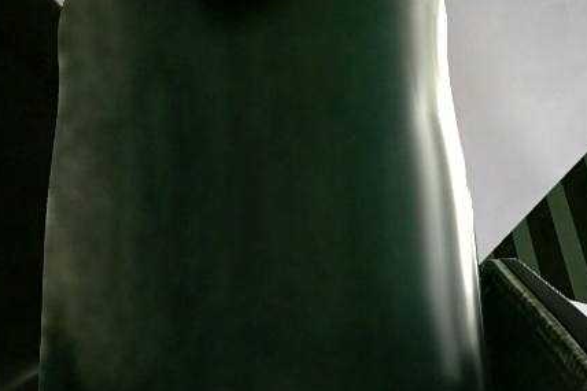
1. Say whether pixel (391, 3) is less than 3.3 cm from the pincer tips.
No
